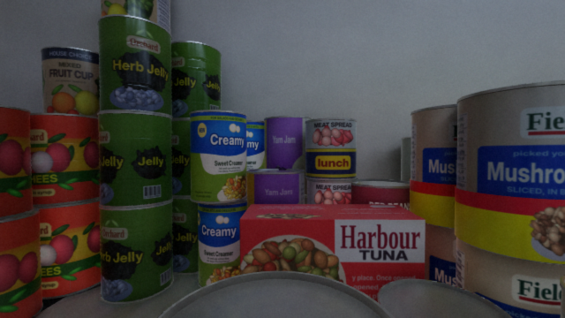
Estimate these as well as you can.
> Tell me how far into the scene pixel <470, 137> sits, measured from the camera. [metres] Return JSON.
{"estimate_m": 0.184}
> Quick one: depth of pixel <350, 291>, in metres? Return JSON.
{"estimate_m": 0.095}
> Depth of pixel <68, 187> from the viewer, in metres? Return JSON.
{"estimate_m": 0.320}
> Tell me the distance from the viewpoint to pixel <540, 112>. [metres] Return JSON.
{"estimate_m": 0.154}
